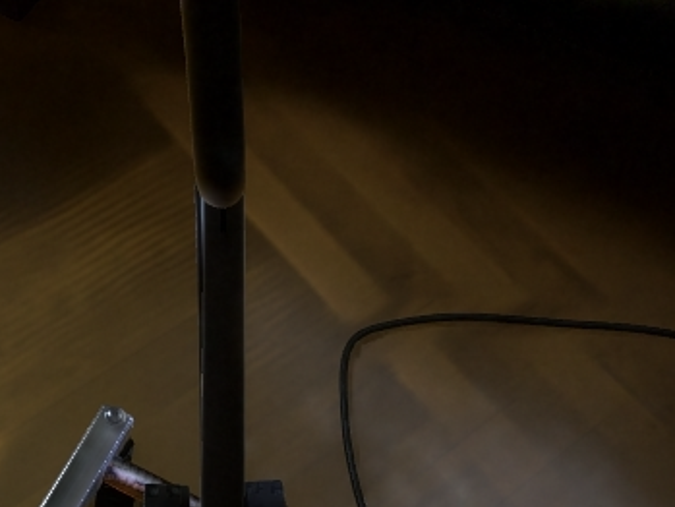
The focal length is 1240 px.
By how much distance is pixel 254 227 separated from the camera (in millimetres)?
1169

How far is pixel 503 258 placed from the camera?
1.18 metres

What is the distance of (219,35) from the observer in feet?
0.45

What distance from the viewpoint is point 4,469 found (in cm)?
101.2

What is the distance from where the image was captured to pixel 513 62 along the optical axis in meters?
1.32

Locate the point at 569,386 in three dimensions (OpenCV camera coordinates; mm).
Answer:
(199, 113, 1121)

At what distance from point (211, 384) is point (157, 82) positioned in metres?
1.09

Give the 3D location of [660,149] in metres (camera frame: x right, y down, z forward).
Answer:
(0.319, -0.105, 1.276)

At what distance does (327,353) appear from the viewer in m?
1.11

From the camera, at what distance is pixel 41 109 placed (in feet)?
3.98

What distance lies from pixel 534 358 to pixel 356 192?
226mm

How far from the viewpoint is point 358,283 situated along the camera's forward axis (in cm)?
115.0

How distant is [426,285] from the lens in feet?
3.80

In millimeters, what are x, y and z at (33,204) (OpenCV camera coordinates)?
(-287, -46, 1152)

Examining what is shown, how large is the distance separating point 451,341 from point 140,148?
13.82 inches

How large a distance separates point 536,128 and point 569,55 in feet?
0.37
